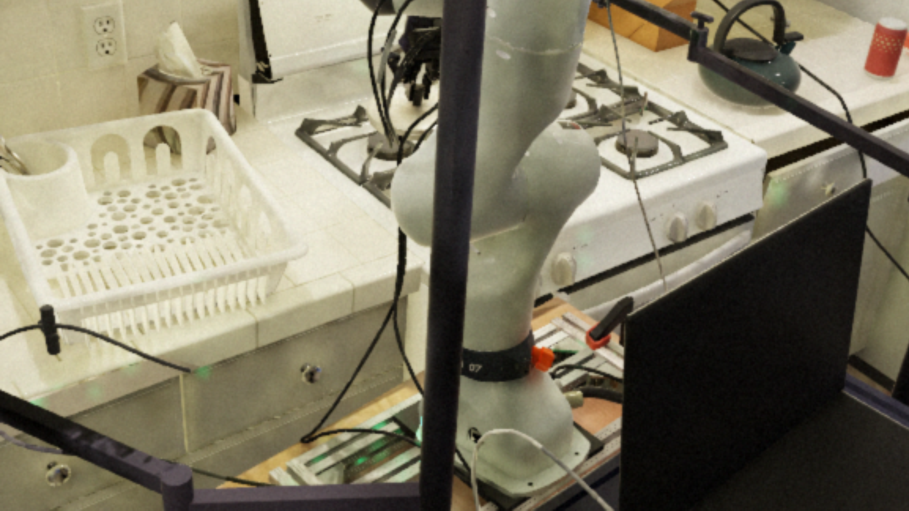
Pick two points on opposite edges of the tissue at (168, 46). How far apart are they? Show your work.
True size: about 8.2 cm
Edges: (160, 30), (183, 77)
Apparent size = sqrt((183 - 160)^2 + (77 - 30)^2) = 52 px
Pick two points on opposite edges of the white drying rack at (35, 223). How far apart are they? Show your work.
True size: about 34.6 cm
Edges: (16, 255), (264, 184)
Apparent size = sqrt((264 - 16)^2 + (255 - 184)^2) = 258 px
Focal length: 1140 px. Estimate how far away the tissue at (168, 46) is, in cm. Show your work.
Depth = focal length * true size / apparent size = 1140 * 8.2 / 52 = 179.8 cm
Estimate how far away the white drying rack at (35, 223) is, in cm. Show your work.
Depth = focal length * true size / apparent size = 1140 * 34.6 / 258 = 152.9 cm
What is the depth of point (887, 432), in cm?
118.5
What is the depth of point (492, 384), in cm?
131.9
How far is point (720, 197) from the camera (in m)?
2.06
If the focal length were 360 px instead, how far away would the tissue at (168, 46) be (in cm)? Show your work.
Depth = focal length * true size / apparent size = 360 * 8.2 / 52 = 56.8 cm
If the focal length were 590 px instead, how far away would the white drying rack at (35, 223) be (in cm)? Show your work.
Depth = focal length * true size / apparent size = 590 * 34.6 / 258 = 79.1 cm
